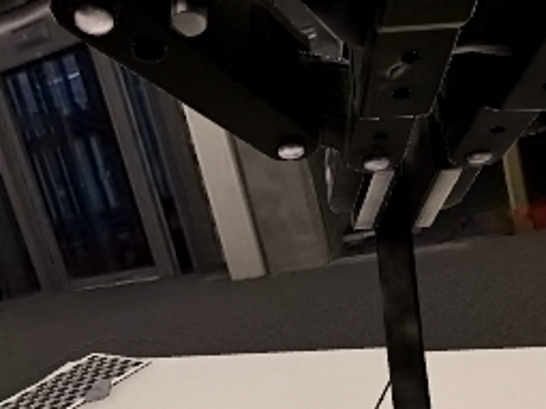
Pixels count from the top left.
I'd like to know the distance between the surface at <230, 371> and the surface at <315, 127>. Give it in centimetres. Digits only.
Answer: 96
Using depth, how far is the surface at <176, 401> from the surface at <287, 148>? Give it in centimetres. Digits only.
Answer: 92
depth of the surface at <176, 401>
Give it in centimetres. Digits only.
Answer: 96
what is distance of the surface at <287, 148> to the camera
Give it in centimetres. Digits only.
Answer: 12
